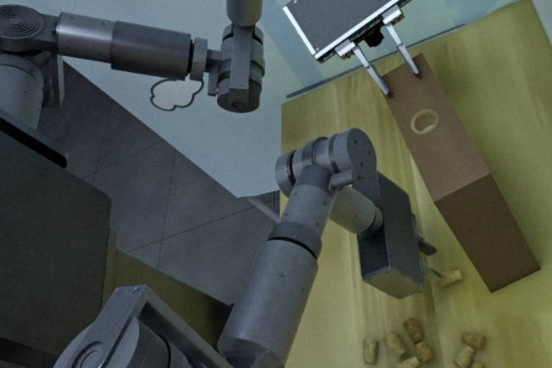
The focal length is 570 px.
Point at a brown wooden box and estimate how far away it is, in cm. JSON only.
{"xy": [420, 115], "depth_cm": 70.9}
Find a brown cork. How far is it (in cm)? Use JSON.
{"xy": [480, 343], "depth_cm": 77.7}
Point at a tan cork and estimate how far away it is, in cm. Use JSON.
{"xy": [395, 340], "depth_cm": 84.7}
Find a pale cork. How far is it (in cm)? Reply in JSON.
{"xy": [414, 361], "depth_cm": 82.1}
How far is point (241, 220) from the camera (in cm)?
228.3
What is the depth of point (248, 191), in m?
1.635
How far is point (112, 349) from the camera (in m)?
0.347
